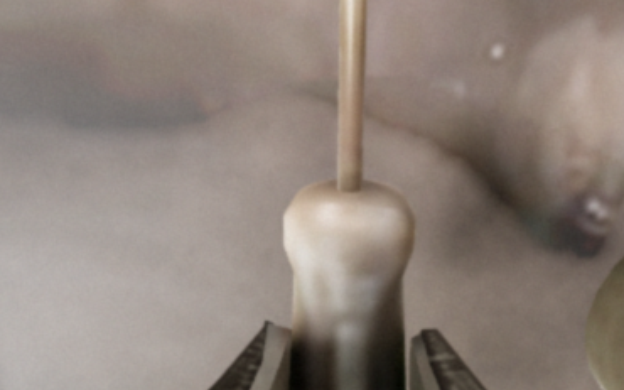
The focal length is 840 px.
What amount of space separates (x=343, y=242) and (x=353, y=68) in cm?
2.5

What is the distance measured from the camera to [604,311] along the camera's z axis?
198 mm

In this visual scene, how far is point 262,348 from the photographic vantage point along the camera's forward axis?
5.12 inches

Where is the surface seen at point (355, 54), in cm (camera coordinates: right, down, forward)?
(0.6, -2.0, 12.0)

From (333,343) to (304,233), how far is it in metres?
0.019

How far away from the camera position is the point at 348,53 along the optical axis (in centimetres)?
12.0

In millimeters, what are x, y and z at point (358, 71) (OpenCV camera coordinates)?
(7, -18, 121)

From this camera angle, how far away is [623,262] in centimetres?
19.8

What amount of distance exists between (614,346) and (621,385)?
1.1 centimetres

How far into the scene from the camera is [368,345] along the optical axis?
13.0 cm

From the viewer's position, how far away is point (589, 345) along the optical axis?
0.674ft

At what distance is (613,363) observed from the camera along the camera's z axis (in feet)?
0.653

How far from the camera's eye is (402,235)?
0.409 ft

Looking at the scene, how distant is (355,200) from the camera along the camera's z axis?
12.5 cm

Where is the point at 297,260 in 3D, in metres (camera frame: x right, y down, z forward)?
(-0.002, 0.010, 0.127)
